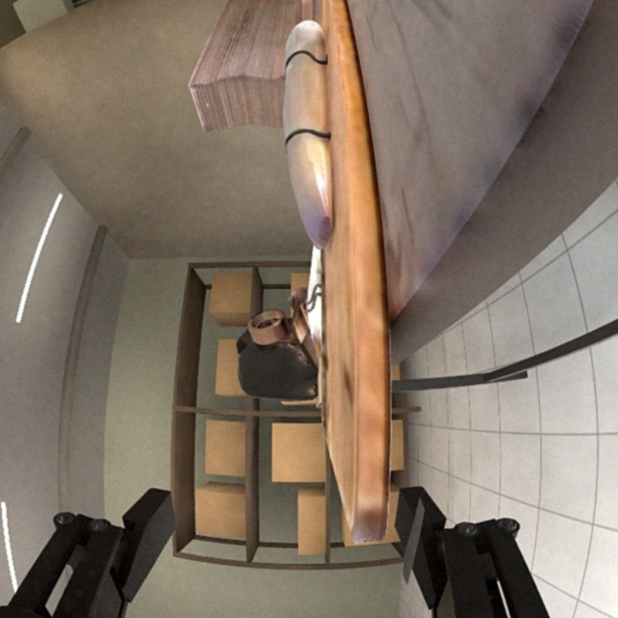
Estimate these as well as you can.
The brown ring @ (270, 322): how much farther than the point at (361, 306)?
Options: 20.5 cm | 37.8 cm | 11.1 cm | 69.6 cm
69.6 cm

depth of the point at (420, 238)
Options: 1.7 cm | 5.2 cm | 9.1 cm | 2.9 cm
9.1 cm

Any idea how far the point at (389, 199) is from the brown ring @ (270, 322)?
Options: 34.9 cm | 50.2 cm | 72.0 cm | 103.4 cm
72.0 cm

